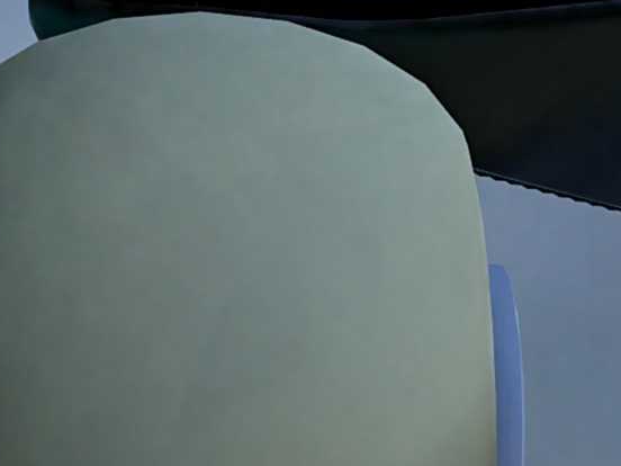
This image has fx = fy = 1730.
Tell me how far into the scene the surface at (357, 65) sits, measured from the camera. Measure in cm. 9 centimetres
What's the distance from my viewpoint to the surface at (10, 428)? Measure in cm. 8 centimetres
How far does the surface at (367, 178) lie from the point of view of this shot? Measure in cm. 8 centimetres
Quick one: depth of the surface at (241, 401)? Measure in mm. 75 millimetres
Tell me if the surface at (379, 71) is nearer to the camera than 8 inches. yes
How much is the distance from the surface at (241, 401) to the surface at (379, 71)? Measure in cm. 2 centimetres
